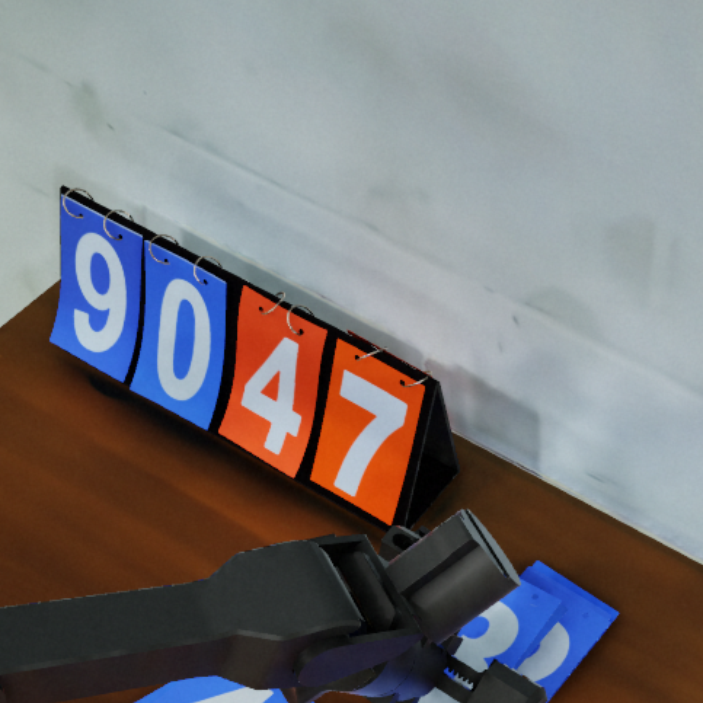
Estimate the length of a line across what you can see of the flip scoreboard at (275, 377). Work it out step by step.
True span ≈ 37.1 cm
Endpoints: (59, 256), (453, 477)
Span in pixels = √((453 − 59)² + (477 − 256)²) = 452 px
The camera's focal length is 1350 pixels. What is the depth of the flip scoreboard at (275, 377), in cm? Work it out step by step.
Depth = focal length × true span ÷ span in pixels = 1350 × 37.1 ÷ 452 = 110.8 cm
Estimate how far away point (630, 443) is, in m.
1.10
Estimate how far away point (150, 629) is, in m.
0.67
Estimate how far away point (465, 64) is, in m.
0.91
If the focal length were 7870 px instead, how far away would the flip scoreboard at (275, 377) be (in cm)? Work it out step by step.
Depth = focal length × true span ÷ span in pixels = 7870 × 37.1 ÷ 452 = 646.0 cm
